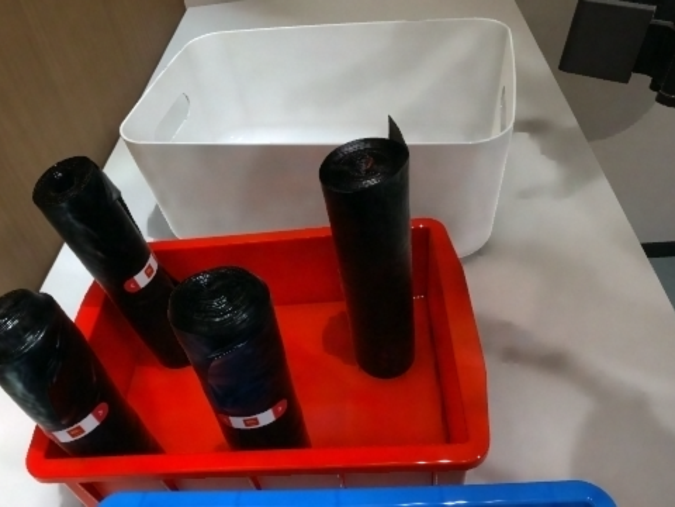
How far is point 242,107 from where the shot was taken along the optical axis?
624mm

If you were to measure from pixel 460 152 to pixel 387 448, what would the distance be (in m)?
0.20

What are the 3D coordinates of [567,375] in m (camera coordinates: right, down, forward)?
(0.149, 0.079, 0.397)

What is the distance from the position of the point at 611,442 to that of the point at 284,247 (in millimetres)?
237

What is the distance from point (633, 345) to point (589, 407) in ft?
0.20

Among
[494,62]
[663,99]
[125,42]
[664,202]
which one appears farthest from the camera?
[664,202]

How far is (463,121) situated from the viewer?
590 mm

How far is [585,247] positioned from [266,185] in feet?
0.84

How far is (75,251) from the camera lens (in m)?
0.34

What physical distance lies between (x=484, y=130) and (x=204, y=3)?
24.17 inches

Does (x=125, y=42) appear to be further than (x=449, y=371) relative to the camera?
Yes

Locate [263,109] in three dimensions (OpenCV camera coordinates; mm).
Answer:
(-78, -152, 622)

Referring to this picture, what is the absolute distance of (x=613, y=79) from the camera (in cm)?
16.0

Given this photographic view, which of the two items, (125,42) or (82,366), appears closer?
(82,366)

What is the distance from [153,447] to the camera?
350 mm

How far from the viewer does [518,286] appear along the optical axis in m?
0.46

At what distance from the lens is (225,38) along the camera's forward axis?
578 millimetres

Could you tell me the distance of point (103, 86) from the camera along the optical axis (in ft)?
2.17

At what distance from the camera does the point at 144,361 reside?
43.4 centimetres

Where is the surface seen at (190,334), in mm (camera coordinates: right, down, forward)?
(-60, 33, 239)

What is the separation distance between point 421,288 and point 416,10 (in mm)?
553

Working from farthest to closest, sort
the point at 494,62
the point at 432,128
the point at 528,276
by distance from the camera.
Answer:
the point at 432,128 → the point at 494,62 → the point at 528,276

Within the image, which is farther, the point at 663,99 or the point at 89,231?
the point at 89,231
